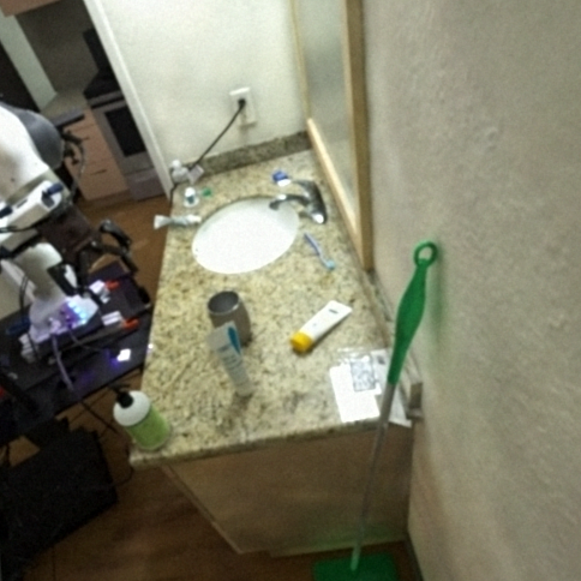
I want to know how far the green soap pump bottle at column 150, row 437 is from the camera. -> Estimated at 733 millimeters.
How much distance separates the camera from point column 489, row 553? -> The camera is 533 millimeters from point column 489, row 553.
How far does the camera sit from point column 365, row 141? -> Around 751 millimeters.
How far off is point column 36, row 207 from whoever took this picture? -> Maybe 560 millimeters.
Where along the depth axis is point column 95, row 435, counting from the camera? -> Close to 1718 millimeters.
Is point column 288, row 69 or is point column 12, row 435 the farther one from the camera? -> point column 288, row 69
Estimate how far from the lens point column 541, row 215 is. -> Estimated at 297 millimeters.
